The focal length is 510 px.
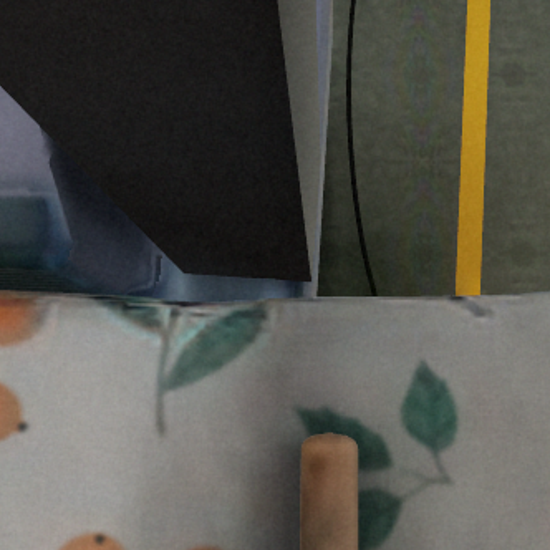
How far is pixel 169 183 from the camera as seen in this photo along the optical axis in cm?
36.0

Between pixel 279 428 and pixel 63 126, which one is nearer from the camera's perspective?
pixel 279 428

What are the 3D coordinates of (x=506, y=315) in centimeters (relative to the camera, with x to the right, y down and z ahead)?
(7.0, 1.3, 14.6)

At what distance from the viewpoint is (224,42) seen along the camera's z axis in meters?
0.227

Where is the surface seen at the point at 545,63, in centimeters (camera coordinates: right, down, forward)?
(52.7, -39.8, 100.3)

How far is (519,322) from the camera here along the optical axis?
14.5 cm

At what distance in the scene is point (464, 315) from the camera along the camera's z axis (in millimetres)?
148

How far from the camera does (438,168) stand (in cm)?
96.5

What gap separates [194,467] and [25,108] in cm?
22.9

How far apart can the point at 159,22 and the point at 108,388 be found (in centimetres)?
14.7

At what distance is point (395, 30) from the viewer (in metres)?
1.055

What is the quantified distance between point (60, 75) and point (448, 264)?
30.38 inches

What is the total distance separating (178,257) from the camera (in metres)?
0.519

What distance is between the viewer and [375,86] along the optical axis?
1025 mm

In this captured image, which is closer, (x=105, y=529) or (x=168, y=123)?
(x=105, y=529)

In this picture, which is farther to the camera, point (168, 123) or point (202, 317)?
point (168, 123)

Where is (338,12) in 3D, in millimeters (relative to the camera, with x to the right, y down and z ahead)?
(134, -499, 1078)

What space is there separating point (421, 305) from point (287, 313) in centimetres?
4.1

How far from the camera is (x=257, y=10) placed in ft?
0.685

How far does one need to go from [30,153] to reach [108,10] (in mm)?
213

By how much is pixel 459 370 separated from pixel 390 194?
2.791 feet
